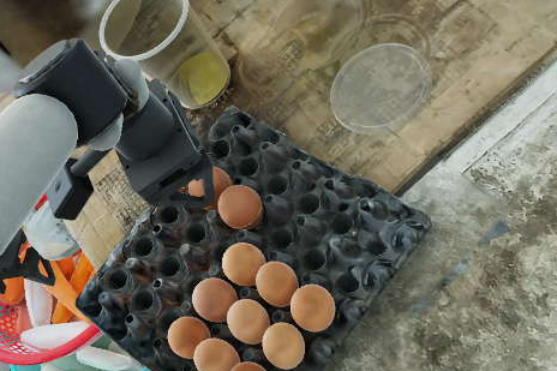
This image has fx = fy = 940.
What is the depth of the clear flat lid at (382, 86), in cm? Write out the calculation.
Real size ≈ 11.2 cm
Opposite edges: (344, 125), (418, 51)
Size in the image = √((418 - 344)² + (125 - 51)²) = 105 px
Depth = focal length × real size / size in the image = 940 × 11.2 / 105 = 100.3 cm
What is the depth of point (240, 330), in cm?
86.5
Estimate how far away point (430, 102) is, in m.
0.98
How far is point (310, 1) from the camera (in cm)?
111.0
